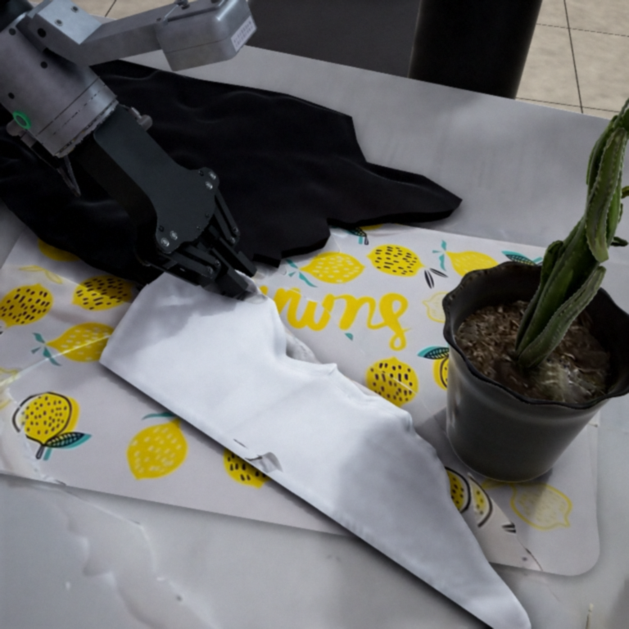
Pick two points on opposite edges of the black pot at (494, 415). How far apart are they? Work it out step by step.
Physical span: about 9.8 cm
Edge pixels: (452, 289), (605, 289)
Apparent span = 605 - 452 = 153 px
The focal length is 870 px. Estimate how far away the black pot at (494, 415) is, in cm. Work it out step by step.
Depth = focal length * physical span / apparent span = 870 * 9.8 / 153 = 55.7 cm
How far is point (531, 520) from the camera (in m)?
0.54
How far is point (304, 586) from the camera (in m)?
0.50
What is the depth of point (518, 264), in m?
0.55
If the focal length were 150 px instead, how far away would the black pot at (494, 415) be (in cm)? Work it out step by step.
Depth = focal length * physical span / apparent span = 150 * 9.8 / 153 = 9.6 cm
